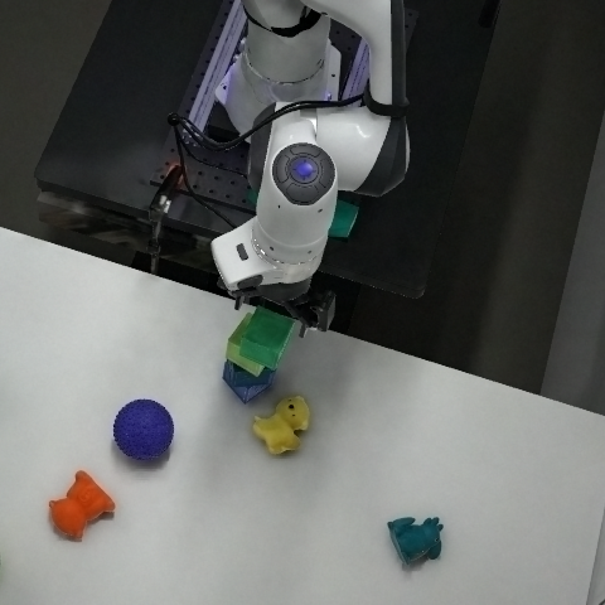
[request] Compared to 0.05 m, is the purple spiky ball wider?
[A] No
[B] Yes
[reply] B
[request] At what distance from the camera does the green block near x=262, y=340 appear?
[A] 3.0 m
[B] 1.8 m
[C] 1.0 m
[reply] B
